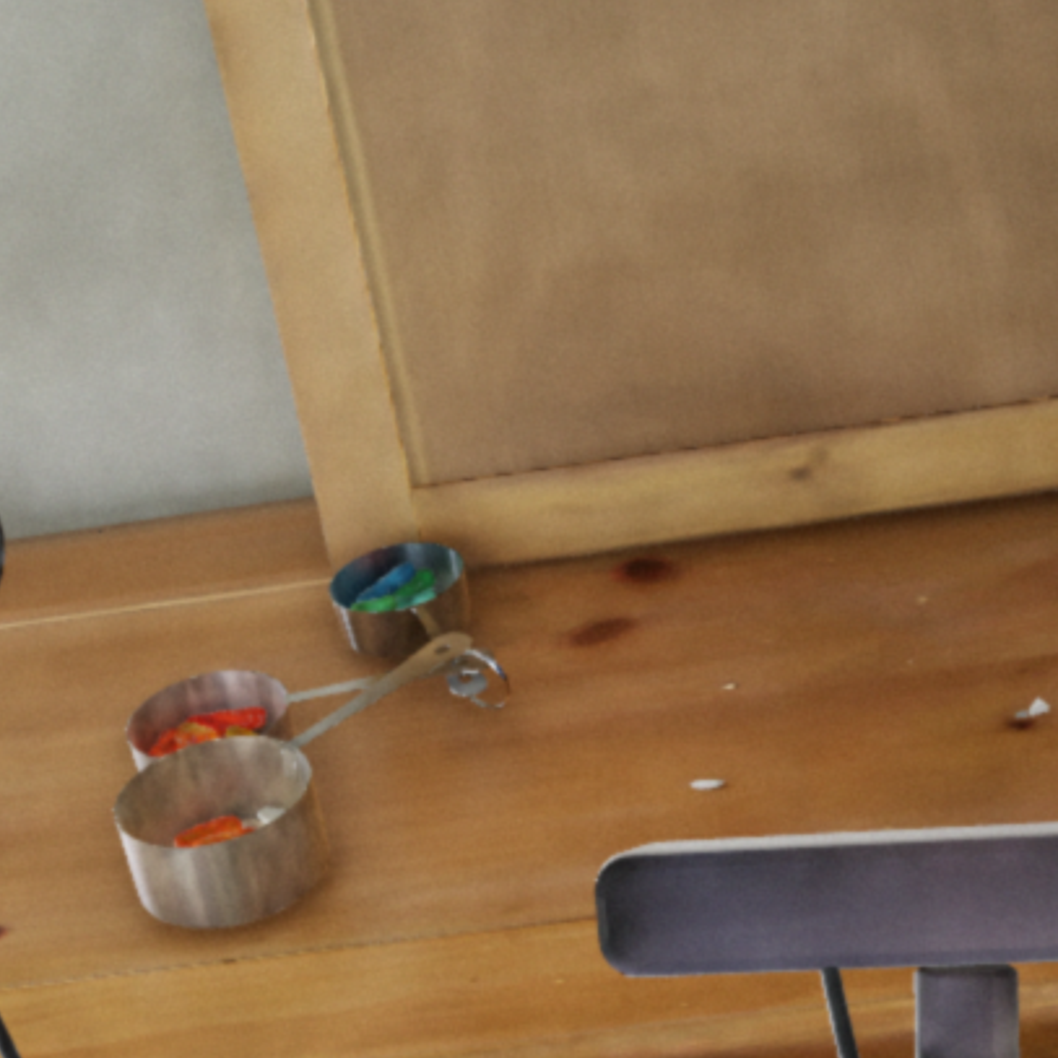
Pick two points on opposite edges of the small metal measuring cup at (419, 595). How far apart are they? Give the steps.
True span: about 5.8 cm
Edge pixels: (338, 616), (465, 584)
Span in pixels = sqrt((465 - 338)^2 + (616 - 584)^2) = 131 px
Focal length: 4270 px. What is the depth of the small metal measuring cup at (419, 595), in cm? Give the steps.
Depth = focal length * true span / span in pixels = 4270 * 5.8 / 131 = 189.1 cm
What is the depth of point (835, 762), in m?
1.759
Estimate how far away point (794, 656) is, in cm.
183.9
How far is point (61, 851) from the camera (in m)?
1.835
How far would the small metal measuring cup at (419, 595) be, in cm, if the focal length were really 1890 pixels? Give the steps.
Depth = focal length * true span / span in pixels = 1890 * 5.8 / 131 = 83.7 cm
